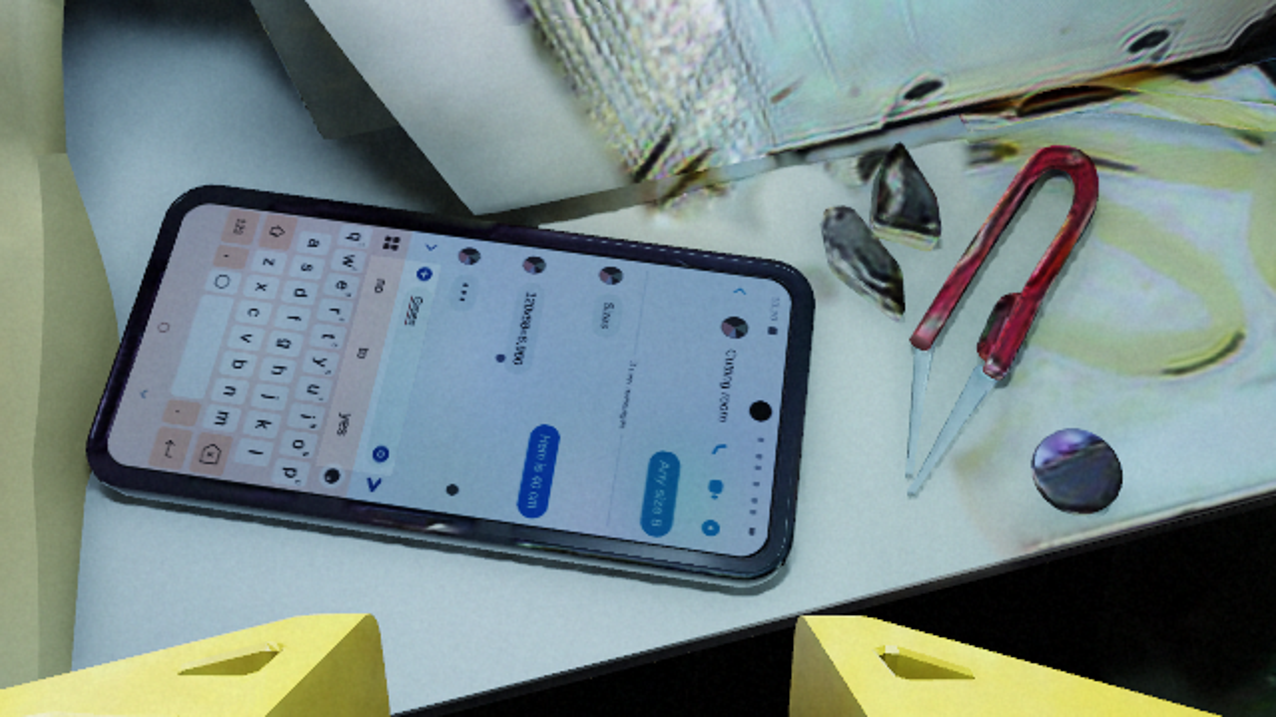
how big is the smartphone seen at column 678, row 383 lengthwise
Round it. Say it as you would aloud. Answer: sixteen centimetres
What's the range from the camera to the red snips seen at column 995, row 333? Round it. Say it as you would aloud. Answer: twenty-four centimetres
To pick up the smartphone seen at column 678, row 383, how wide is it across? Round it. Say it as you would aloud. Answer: eight centimetres
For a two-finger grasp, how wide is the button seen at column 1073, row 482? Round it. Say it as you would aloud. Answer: two centimetres
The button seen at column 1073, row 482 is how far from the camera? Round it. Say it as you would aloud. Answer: twenty-four centimetres
